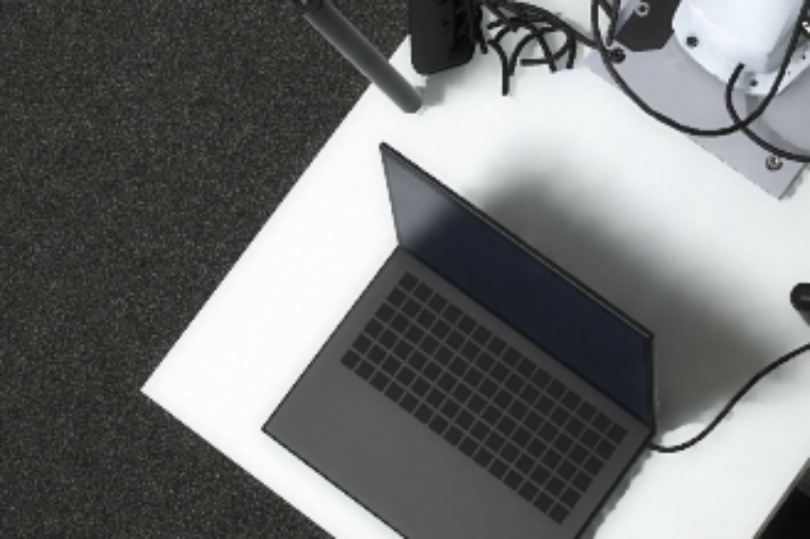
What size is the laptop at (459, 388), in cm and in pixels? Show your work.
Physical span ~ 32.9 cm
Edges: (349, 310), (611, 497)
Span in pixels = sqrt((611 - 349)**2 + (497 - 310)**2) = 322 px
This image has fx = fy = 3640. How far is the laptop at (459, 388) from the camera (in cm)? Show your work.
Depth = focal length * physical span / span in pixels = 3640 * 32.9 / 322 = 371.9 cm
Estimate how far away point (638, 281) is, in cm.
362.7
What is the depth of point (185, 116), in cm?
455.5
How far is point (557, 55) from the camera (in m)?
3.693
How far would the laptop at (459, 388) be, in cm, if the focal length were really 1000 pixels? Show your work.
Depth = focal length * physical span / span in pixels = 1000 * 32.9 / 322 = 102.2 cm
